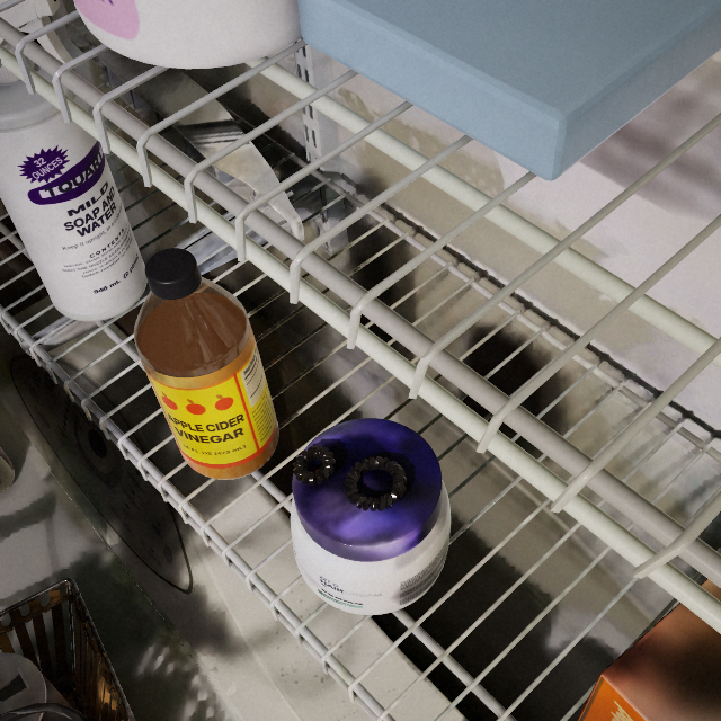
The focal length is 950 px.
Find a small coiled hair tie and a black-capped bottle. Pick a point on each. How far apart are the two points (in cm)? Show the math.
Small coiled hair tie: pixel (311, 479), depth ≈ 54.9 cm
Black-capped bottle: pixel (215, 329), depth ≈ 55.5 cm
Offset in the image plane ≈ 10.4 cm
Depth offset = 55.5 − 54.9 = 0.6 cm
Straight-line distance = √(offset in the image plane² + depth offset²) = √(10.4² + 0.6²) = 10.4 cm
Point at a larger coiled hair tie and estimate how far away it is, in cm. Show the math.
Position in the image: (383, 463)
Edges: (344, 483), (406, 483)
Apparent size = 406 − 344 = 62 px
Actual size ≈ 3.6 cm
Depth = focal length × actual size ÷ apparent size = 950 × 3.6 ÷ 62 = 55.2 cm
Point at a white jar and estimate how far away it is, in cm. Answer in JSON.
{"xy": [336, 581], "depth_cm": 56.3}
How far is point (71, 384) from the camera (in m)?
0.730
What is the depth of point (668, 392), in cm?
23.0
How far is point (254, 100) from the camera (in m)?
0.937
